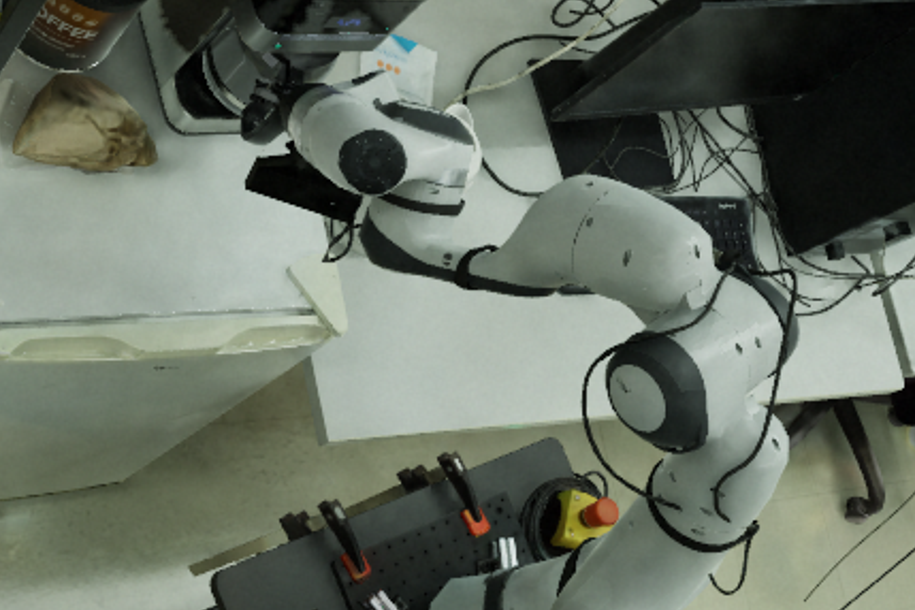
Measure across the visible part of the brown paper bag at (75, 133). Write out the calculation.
Real size ≈ 11.5 cm
Endpoints: (74, 170), (79, 74)
Size in pixels = √((79 − 74)² + (170 − 74)²) = 96 px
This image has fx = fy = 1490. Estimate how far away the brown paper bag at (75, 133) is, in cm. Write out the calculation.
Depth = focal length × real size ÷ size in pixels = 1490 × 11.5 ÷ 96 = 178.5 cm
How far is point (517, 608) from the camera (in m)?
1.79
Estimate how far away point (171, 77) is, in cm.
190.2
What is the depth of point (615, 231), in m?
1.42
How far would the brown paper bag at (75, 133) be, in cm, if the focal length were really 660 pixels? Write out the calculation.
Depth = focal length × real size ÷ size in pixels = 660 × 11.5 ÷ 96 = 79.1 cm
